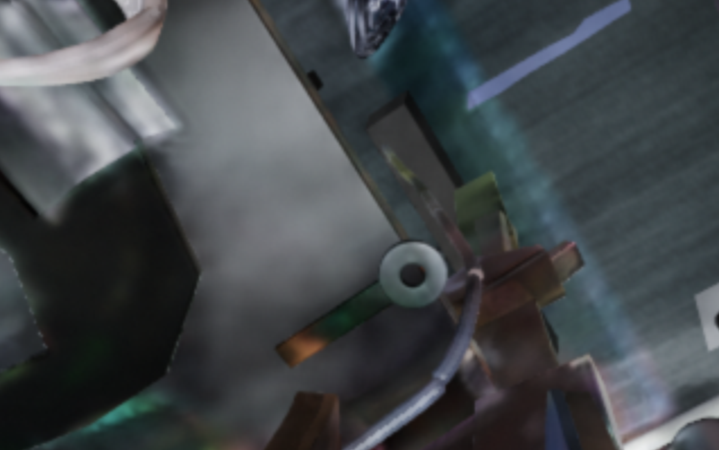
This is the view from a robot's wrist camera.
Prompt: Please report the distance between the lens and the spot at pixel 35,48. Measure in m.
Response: 0.181 m.

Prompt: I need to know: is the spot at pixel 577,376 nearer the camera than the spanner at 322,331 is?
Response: Yes.

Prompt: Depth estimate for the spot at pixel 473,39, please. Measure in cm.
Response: 98.7 cm.

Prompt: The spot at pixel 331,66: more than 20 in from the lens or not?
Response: Yes.

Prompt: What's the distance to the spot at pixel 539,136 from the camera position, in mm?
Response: 1021 mm.

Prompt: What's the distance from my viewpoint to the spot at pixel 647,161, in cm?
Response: 101.7 cm.

